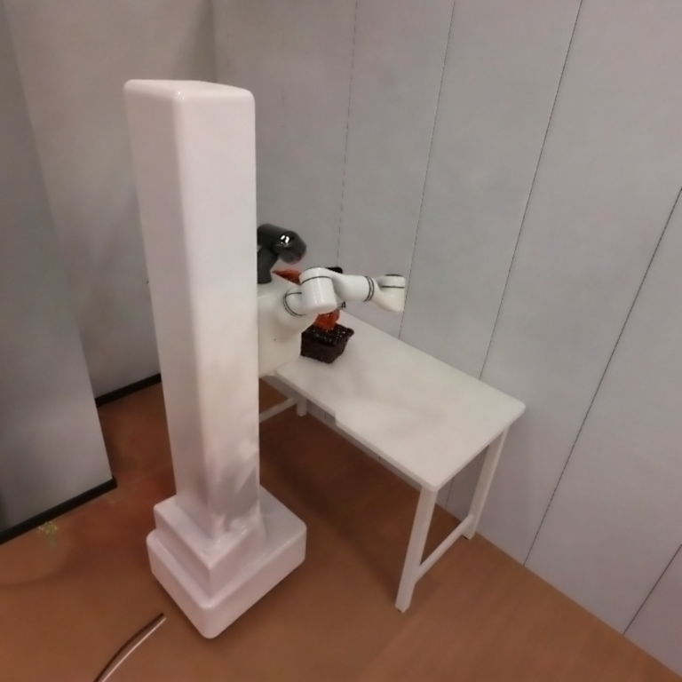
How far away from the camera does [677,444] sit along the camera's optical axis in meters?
1.504

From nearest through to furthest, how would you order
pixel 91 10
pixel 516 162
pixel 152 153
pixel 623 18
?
pixel 152 153
pixel 623 18
pixel 516 162
pixel 91 10

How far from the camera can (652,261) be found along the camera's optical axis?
1395 millimetres

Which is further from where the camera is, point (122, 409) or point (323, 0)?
point (122, 409)

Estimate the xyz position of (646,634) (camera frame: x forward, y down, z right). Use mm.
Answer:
(1787, 1064, 1106)

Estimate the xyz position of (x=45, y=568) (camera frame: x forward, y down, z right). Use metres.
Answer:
(1.909, 0.882, -1.144)

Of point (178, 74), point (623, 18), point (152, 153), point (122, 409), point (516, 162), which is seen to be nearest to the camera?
point (152, 153)

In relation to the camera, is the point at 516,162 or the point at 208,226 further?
the point at 516,162

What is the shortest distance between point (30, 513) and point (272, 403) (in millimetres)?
1275

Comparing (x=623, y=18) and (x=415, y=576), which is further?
(x=415, y=576)

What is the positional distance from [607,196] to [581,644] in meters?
1.588

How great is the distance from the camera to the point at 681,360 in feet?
4.669

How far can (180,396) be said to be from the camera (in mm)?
1383

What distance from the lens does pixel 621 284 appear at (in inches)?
57.90

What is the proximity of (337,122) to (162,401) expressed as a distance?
70.77 inches

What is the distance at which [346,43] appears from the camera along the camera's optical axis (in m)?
1.878

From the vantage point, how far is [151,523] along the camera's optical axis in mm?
2122

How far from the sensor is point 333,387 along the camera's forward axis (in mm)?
1819

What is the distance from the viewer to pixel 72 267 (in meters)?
2.351

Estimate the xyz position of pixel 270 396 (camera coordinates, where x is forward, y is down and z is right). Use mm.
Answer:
(2949, 332, -422)

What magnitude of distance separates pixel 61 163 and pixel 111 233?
37.7cm

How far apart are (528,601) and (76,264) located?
247.8cm

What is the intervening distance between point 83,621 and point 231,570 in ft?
2.024
